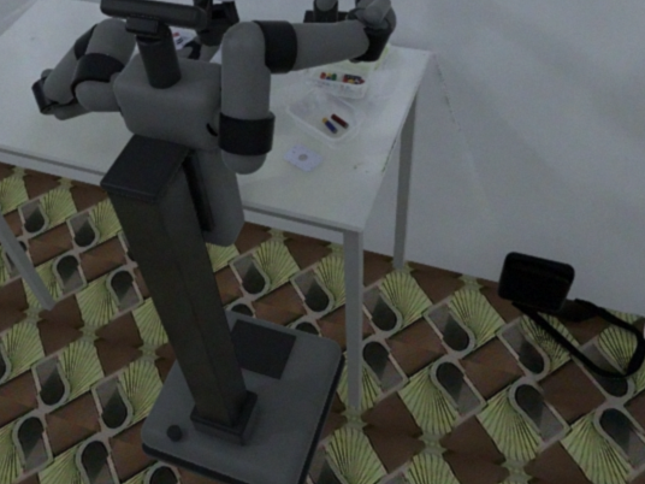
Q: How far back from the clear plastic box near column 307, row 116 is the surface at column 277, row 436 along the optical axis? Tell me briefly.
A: About 0.3 meters.
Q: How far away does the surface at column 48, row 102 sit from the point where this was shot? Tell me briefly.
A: About 1.4 meters.
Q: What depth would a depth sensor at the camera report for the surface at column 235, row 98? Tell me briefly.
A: About 1.1 meters from the camera.
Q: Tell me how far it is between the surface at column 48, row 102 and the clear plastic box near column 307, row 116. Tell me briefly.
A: Estimated: 0.6 meters.
